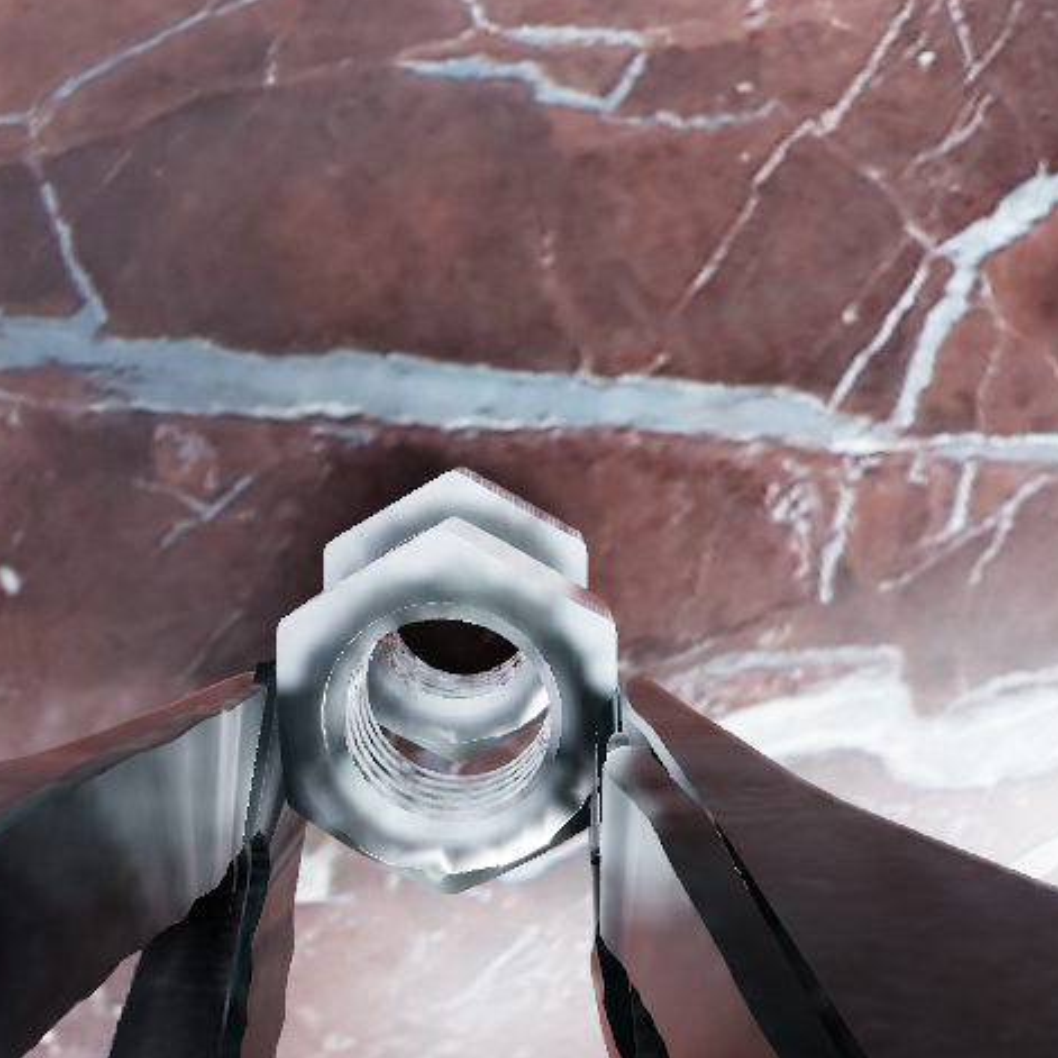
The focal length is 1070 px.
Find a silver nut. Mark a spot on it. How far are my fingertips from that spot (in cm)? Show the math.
Where the fingertips would meet: at (458, 763), depth ~ 8.0 cm
Silver nut: at (333, 737), depth ~ 7.1 cm
Ahead = object depth - fingertip depth = 7.1 - 8.0 = -0.9 cm
Right of the fingertips ~ -0.8 cm
Down from the fingertips ~ -0.4 cm
Total distance = sqrt(ahead**2 + right**2 + down**2) = sqrt((-0.9)**2 + (-0.8)**2 + (-0.4)**2) = 1.3 cm
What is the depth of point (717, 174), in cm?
10.4
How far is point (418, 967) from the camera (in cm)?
10.6
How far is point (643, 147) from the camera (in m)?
0.104
